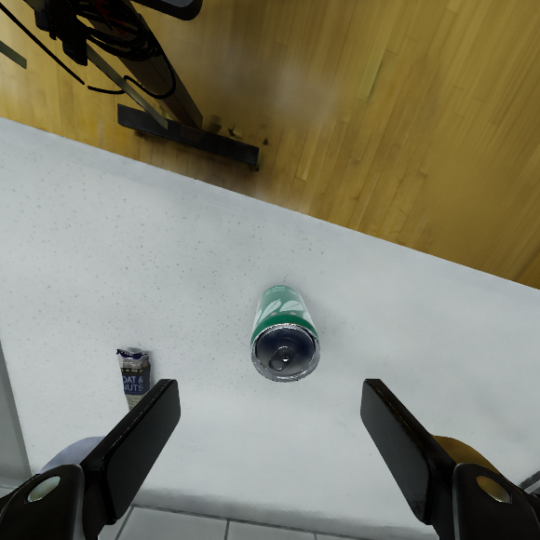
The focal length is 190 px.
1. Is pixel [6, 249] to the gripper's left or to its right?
left
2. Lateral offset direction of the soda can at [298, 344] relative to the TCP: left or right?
right
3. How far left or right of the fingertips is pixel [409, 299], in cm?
17.6 cm to the right
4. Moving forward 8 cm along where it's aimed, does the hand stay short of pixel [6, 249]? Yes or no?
yes
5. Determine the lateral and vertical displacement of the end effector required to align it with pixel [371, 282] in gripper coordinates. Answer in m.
0.123 m to the right, 0.037 m up
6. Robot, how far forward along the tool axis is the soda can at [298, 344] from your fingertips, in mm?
43 mm
